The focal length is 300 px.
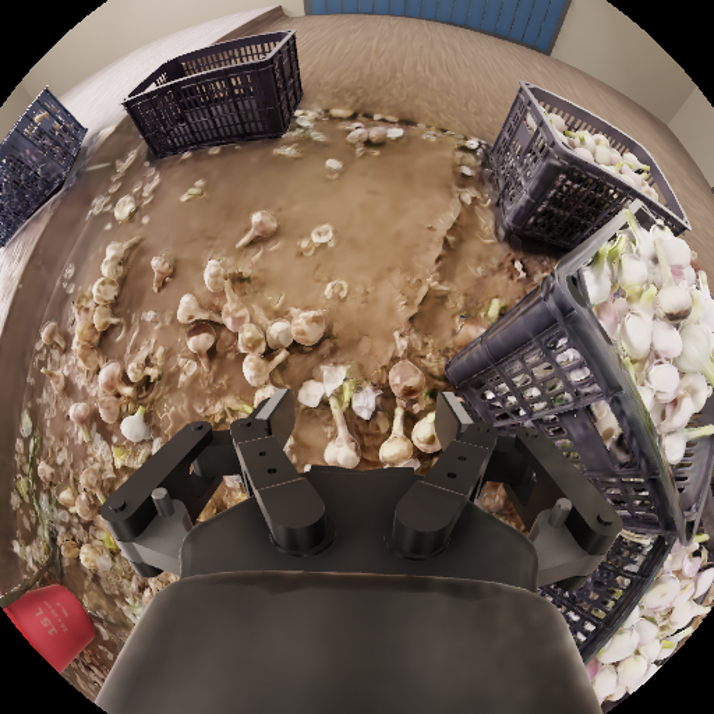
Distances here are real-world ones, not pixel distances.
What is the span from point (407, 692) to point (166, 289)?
622mm

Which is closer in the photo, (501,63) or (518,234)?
(518,234)

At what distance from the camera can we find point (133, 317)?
466 mm

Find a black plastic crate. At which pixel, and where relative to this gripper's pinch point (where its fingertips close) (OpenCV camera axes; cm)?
(575,610), offset (29.0, 31.5, 7.0)

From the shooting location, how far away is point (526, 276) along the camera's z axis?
1.642ft

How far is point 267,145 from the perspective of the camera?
1.935 ft

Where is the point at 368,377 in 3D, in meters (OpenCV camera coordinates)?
(0.018, 0.030, 0.447)

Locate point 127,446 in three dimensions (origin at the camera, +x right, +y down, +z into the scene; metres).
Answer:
(-0.409, 0.160, 0.409)

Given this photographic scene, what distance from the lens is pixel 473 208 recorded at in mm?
537

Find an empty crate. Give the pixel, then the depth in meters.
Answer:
[258, 106], 0.499 meters

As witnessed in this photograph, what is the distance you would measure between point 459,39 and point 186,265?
184.0 centimetres

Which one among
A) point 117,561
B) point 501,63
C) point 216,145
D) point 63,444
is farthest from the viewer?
point 501,63

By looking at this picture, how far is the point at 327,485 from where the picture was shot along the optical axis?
0.247 ft

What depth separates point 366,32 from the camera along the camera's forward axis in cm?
86.8

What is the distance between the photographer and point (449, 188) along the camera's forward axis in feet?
1.80

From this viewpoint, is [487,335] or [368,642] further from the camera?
[487,335]

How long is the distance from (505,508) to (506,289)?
1.240 feet

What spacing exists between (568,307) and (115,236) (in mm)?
872

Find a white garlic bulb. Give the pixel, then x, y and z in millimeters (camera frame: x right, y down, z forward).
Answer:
(138, 433), at (-355, 124, 387)

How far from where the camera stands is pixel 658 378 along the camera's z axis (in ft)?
0.61
